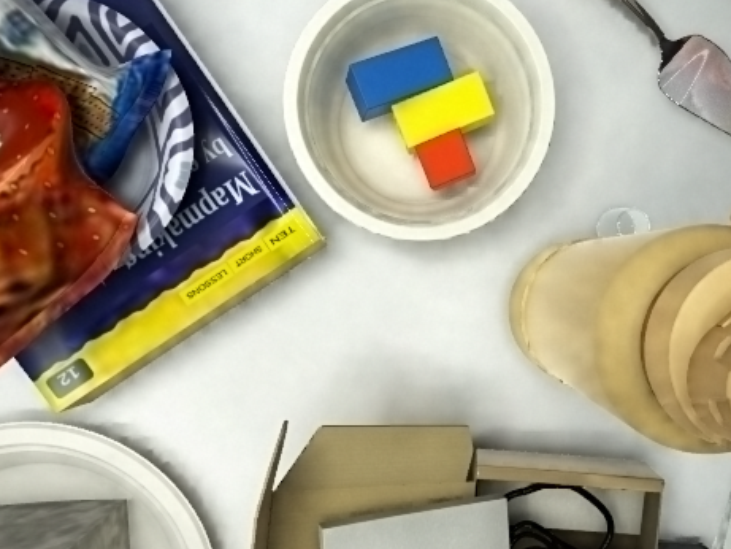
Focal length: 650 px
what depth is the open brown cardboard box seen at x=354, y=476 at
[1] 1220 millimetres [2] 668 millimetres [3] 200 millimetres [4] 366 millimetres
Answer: 4
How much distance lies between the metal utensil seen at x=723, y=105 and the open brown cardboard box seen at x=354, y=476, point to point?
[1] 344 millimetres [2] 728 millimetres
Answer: 1
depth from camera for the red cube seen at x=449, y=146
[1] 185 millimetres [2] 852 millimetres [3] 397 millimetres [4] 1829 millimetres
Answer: 3
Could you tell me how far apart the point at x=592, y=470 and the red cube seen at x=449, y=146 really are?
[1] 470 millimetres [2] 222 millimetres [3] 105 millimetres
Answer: 2
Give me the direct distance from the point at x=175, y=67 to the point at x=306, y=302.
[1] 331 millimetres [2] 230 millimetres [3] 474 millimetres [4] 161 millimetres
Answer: 4
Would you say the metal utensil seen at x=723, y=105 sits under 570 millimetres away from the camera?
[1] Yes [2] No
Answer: 1
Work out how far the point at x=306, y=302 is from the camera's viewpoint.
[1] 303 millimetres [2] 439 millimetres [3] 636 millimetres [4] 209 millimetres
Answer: 2
